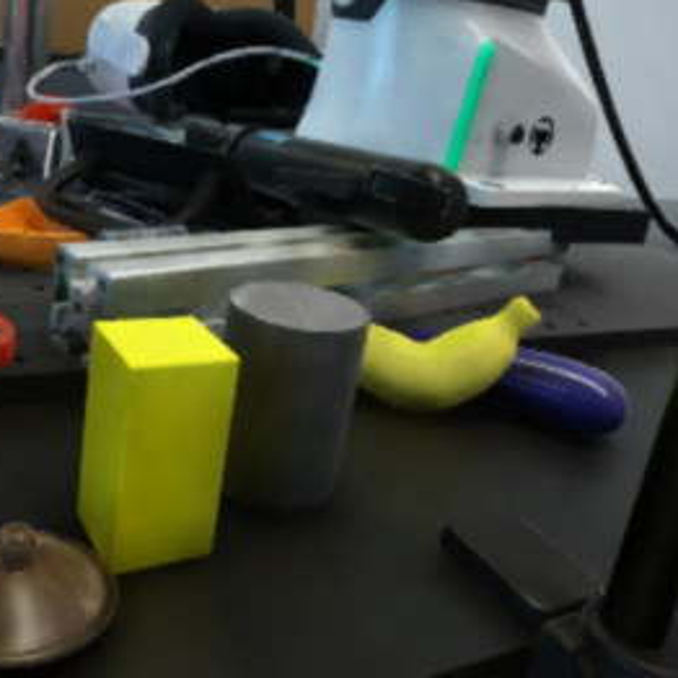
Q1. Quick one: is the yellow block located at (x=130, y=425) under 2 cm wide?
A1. nope

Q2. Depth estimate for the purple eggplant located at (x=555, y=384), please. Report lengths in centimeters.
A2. Roughly 33.2 cm.

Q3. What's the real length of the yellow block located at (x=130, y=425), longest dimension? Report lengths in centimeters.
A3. I'd put the yellow block located at (x=130, y=425) at 6.7 cm.

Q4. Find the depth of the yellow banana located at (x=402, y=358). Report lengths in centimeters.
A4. Its depth is about 32.6 cm.

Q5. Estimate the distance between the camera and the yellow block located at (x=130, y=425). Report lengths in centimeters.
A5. The yellow block located at (x=130, y=425) sits about 19.7 cm away.

